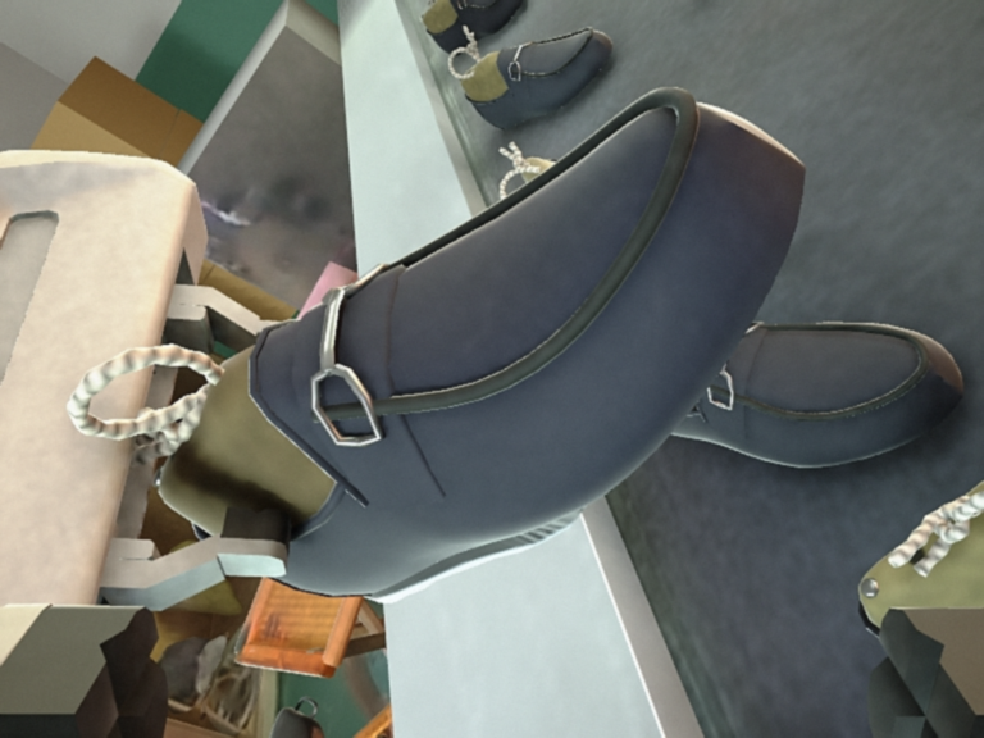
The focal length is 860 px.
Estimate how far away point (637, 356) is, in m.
0.182
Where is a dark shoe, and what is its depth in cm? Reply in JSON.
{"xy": [393, 399], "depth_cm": 20.8}
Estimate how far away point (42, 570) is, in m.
0.224
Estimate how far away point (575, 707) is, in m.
0.495
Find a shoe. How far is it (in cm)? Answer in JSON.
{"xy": [511, 87], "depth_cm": 102.3}
